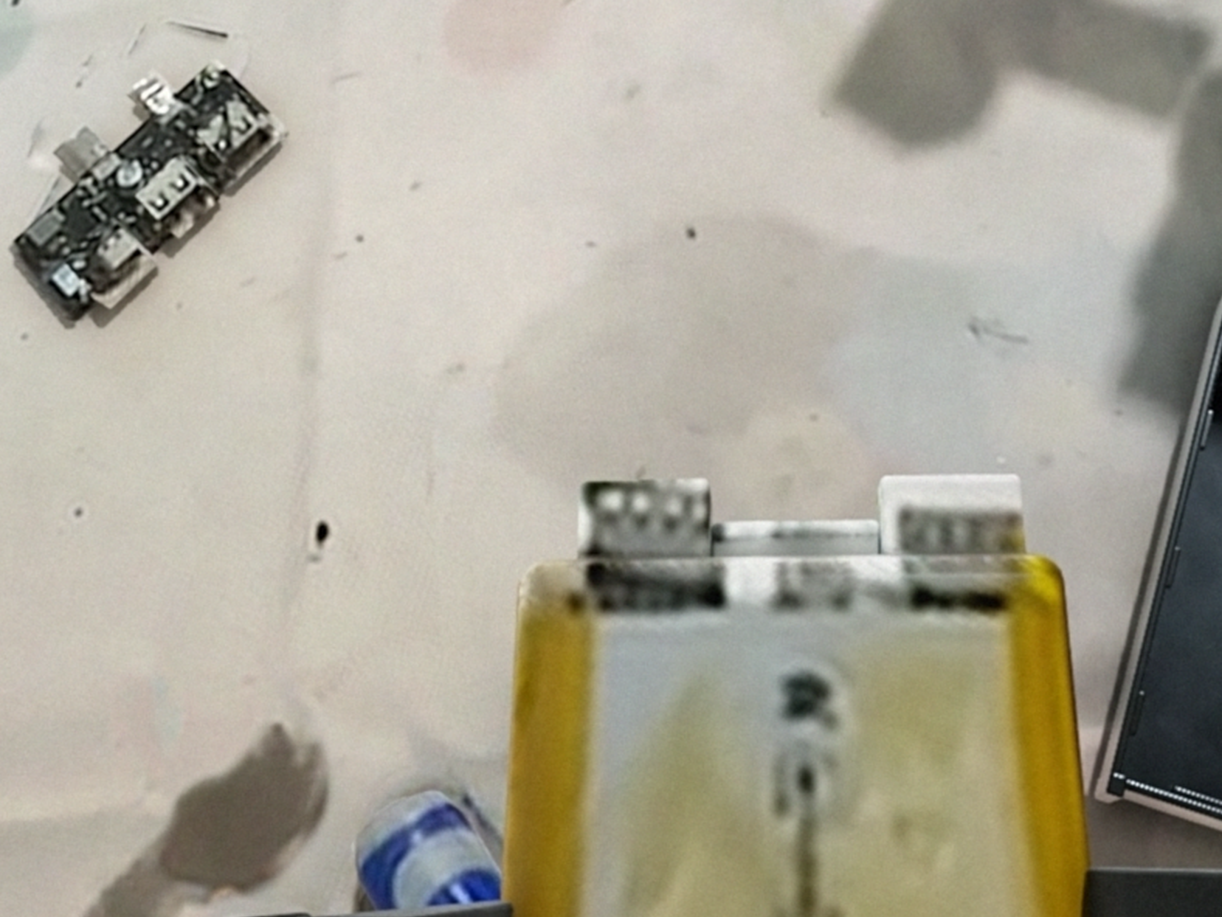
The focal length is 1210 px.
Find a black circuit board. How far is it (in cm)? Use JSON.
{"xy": [118, 219], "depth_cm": 27.3}
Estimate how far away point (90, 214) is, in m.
0.275
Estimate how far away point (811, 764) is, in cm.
11.0
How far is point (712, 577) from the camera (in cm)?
11.5
